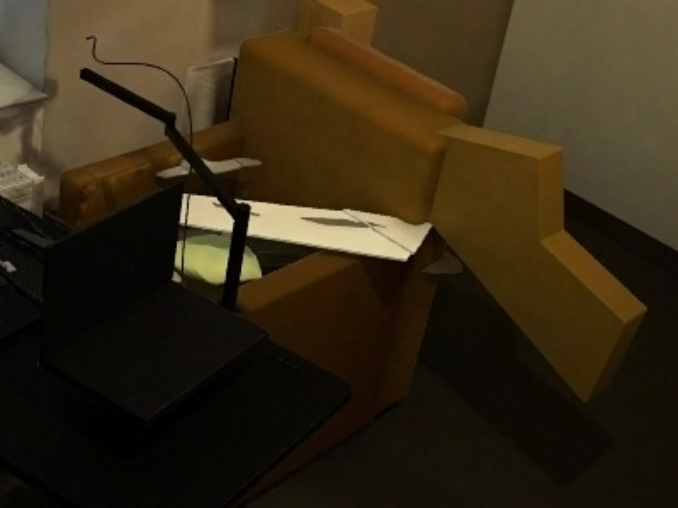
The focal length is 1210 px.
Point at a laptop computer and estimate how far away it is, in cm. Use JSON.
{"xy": [96, 272], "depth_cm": 219.3}
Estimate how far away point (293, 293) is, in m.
2.81
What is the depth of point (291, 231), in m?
2.97
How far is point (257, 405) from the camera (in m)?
2.33
